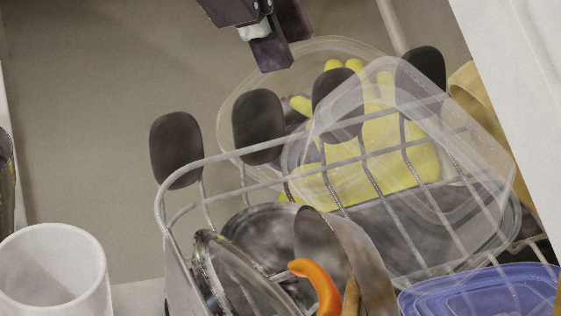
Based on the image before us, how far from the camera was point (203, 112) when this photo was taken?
185.8cm

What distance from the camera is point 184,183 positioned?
133.3 centimetres

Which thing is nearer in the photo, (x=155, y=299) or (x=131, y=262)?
(x=155, y=299)

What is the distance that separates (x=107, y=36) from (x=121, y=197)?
223mm

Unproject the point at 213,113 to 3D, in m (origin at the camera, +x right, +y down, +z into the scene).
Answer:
(-0.064, -0.042, 1.858)

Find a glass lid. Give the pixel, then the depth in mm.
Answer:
(236,280), 1187 mm

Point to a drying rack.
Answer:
(166, 145)

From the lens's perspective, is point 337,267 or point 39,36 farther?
point 39,36

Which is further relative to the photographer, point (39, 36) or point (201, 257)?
point (39, 36)

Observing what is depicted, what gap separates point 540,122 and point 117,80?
1020 millimetres

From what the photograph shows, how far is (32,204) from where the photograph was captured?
1.754 metres

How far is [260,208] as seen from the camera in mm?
1349

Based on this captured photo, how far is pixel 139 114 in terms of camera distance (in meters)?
1.849

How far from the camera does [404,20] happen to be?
6.224 feet

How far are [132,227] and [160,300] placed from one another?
1.224 ft

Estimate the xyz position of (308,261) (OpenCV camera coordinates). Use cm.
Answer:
(1.7, 6.5, 121.5)

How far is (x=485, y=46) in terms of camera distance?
97.7 centimetres

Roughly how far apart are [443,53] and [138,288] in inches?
19.80

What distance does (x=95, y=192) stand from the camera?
177.1cm
